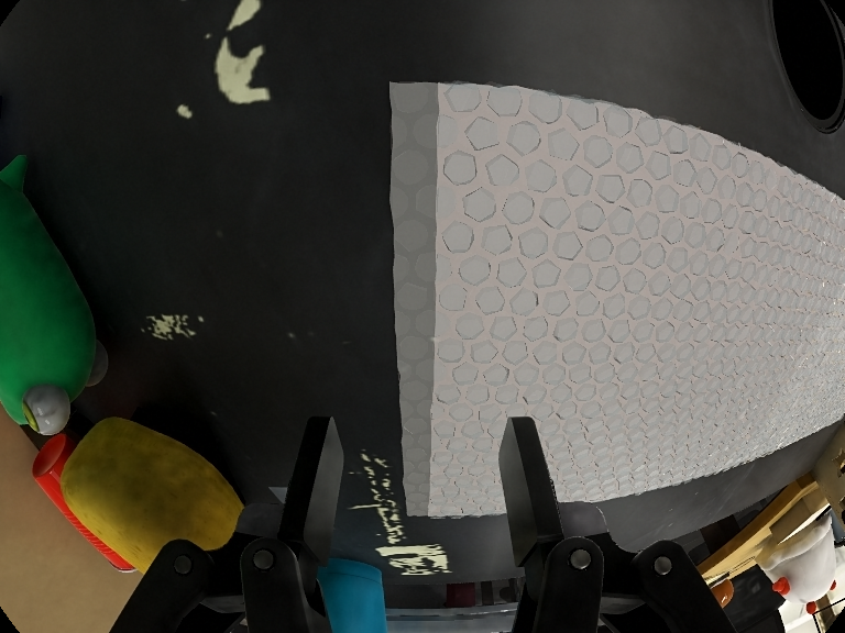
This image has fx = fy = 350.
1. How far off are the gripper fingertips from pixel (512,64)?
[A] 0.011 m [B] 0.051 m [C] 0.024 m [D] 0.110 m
D
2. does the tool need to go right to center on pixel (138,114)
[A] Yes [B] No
B
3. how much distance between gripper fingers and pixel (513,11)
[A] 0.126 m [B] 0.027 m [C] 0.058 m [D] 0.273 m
A
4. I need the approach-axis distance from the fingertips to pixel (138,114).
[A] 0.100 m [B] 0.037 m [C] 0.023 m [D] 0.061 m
B
